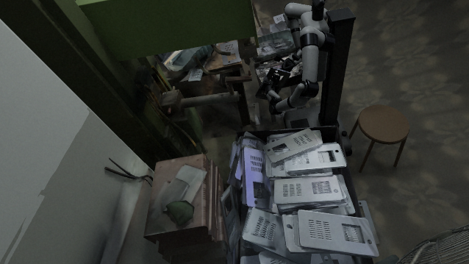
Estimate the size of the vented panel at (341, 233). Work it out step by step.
Real size ≈ 27.8 cm
Edges: (298, 228), (374, 238)
Apparent size = √((374 - 298)² + (238 - 228)²) = 77 px
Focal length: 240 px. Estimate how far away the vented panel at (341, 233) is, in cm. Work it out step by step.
Distance = focal length × real size / apparent size = 240 × 27.8 / 77 = 86.6 cm
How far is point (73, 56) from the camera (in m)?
0.95
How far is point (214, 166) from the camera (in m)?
1.03
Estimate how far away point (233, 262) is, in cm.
105.4
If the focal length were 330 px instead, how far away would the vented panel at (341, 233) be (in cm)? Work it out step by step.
Distance = focal length × real size / apparent size = 330 × 27.8 / 77 = 119.1 cm
